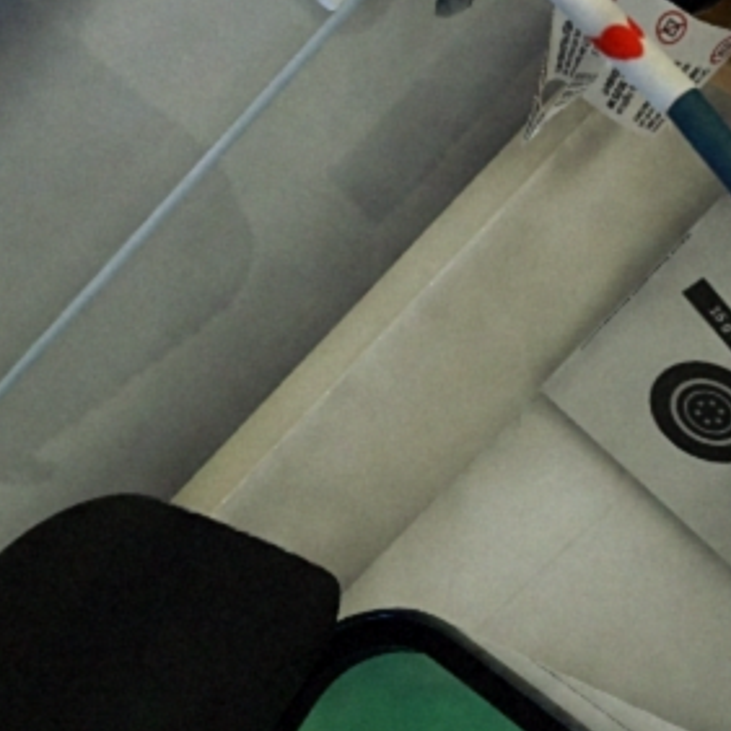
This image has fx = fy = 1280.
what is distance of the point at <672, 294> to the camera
19.7 inches
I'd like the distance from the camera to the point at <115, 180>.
14.4 inches
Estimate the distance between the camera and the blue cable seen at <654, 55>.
10.8 inches
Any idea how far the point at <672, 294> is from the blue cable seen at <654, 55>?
9.3 inches
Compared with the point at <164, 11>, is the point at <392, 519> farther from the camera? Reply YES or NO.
YES
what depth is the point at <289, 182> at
16.0 inches
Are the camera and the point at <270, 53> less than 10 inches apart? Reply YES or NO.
NO
